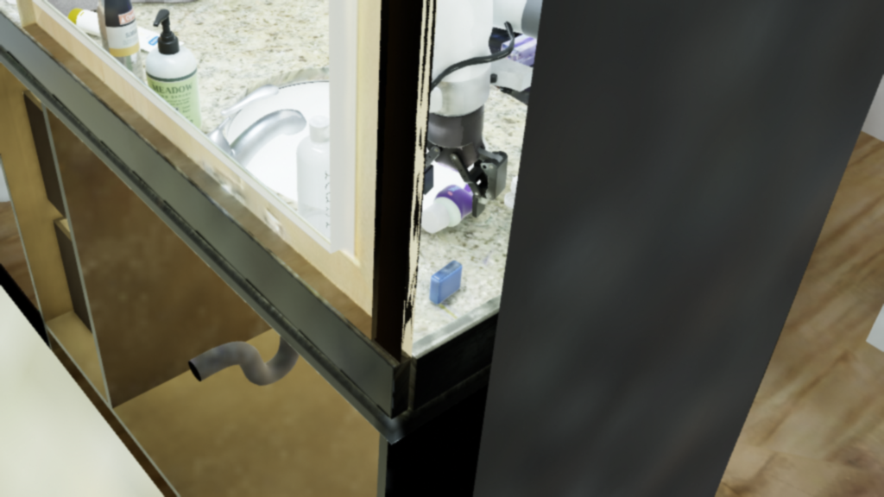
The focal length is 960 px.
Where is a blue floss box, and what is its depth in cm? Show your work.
Position in the image: (440, 287)
Edges: (429, 294), (461, 270)
Apparent size = √((461 - 429)² + (294 - 270)²) = 40 px
Real size ≈ 4.8 cm
Distance from the camera = focal length × real size / apparent size = 960 × 4.8 / 40 = 115.2 cm
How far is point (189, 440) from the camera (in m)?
1.870
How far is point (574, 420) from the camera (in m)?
0.993
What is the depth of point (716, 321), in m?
1.131
